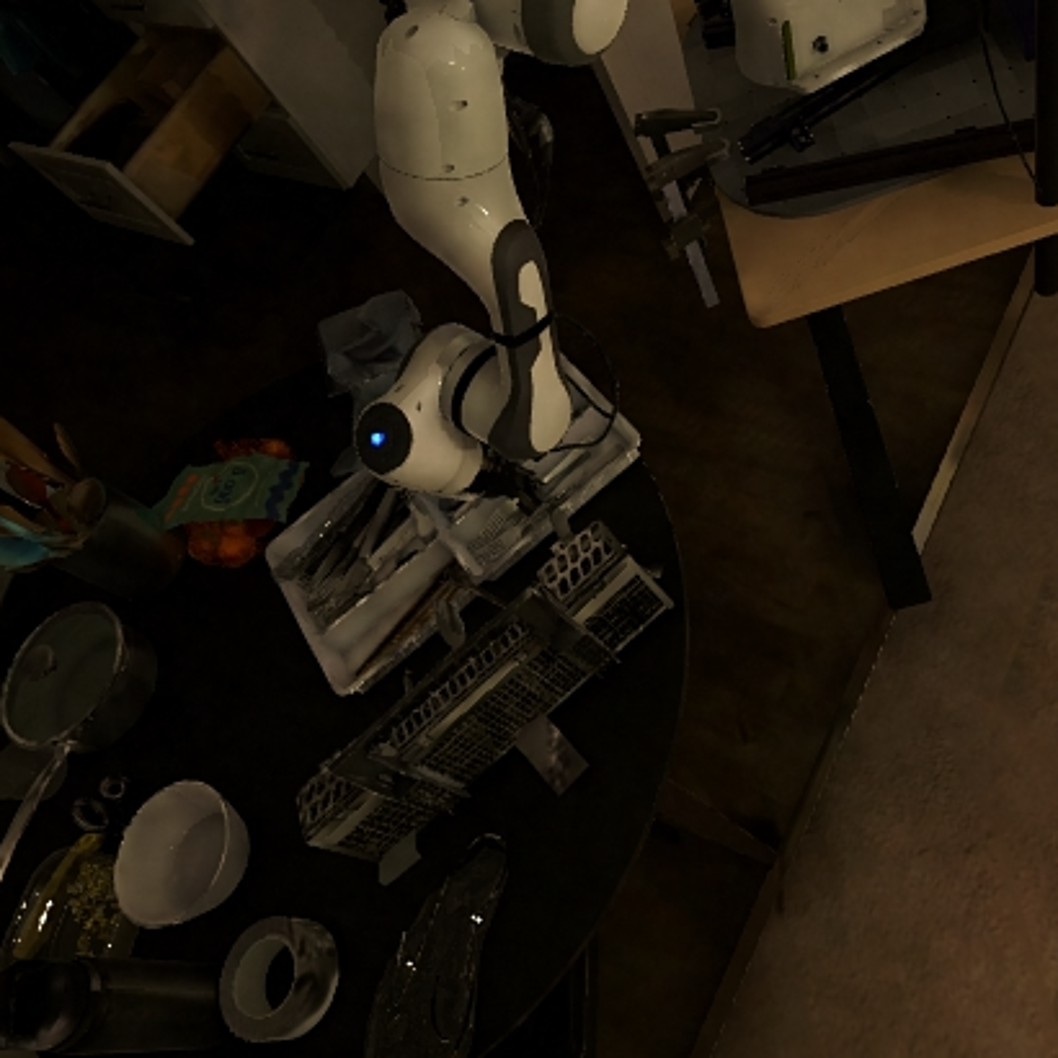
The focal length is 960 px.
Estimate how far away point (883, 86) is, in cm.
113.8
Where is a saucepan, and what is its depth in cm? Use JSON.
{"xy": [132, 690], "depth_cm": 132.1}
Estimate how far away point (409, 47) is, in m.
0.736
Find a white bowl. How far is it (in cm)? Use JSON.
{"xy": [184, 850], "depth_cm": 121.4}
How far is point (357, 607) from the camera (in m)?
1.257
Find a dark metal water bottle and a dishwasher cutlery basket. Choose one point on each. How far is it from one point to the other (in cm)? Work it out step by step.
Dark metal water bottle: pixel (140, 994), depth ≈ 97.7 cm
Dishwasher cutlery basket: pixel (398, 772), depth ≈ 103.5 cm
Difference across the image ≈ 32.2 cm
Depth difference = 103.5 - 97.7 = 5.8 cm
Straight-line distance = √(difference across the image² + depth difference²) = √(32.2² + 5.8²) = 32.7 cm
